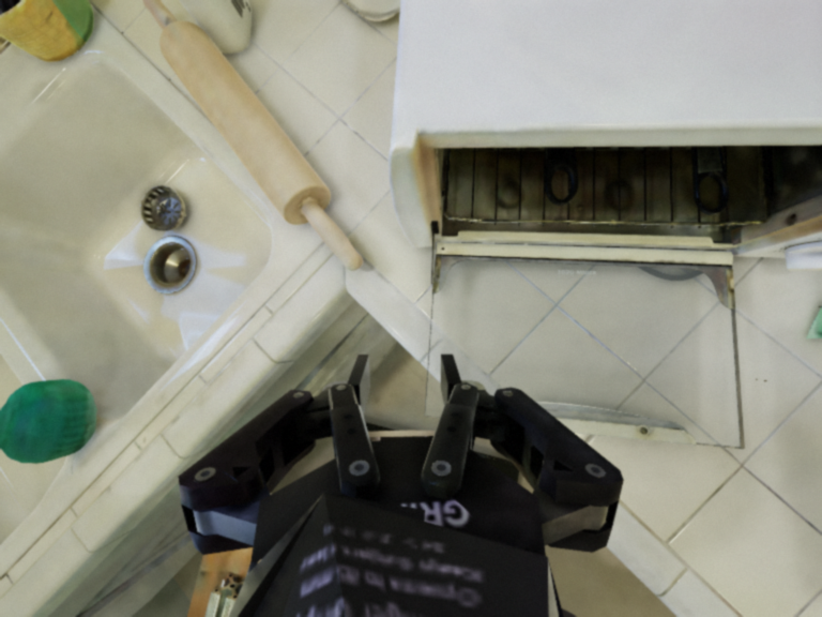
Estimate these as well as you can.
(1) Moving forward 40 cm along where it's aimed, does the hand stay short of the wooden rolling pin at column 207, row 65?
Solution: no
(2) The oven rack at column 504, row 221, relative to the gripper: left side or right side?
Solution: It's right for the oven rack at column 504, row 221.
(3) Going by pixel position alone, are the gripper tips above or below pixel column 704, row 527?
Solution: The gripper tips appear above pixel column 704, row 527 in the image.
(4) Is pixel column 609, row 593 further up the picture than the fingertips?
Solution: No.
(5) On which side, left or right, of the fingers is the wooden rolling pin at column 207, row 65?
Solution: Hmm, left.
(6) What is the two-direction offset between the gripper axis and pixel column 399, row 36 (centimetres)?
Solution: Slide 0.2 cm to the left and 18.2 cm up.
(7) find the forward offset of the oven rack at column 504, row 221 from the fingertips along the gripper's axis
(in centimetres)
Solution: Roughly 10.9 cm ahead of the tips.
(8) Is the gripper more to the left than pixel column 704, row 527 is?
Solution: yes
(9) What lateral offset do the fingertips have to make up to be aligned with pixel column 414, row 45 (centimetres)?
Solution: Something like 0.6 cm to the right.
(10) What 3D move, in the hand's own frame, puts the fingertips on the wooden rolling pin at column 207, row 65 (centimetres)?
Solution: In the gripper's own frame, the offset from the fingertips to the wooden rolling pin at column 207, row 65 is 22.2 cm to the left, 25.5 cm up and 23.2 cm forward.
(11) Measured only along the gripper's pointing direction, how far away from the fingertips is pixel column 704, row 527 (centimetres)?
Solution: Still 5.5 cm.
